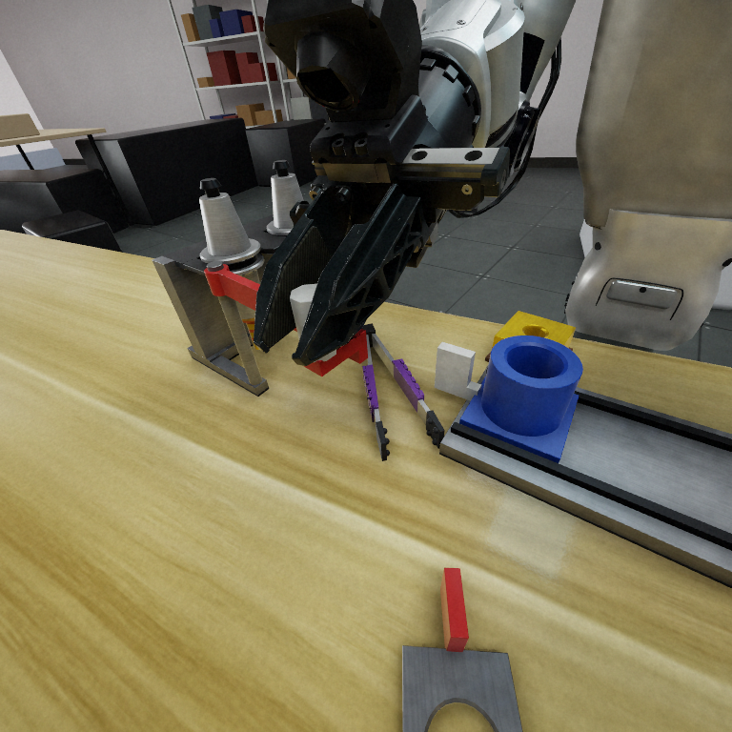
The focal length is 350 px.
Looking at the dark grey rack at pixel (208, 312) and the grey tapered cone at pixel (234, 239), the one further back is the dark grey rack.
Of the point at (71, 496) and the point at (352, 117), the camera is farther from the point at (71, 496).
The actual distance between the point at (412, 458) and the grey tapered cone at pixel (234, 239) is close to 19.4 cm.
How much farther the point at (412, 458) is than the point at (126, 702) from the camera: 8.4 cm.
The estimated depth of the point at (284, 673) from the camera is 15.0 cm.
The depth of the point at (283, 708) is 14.2 cm.
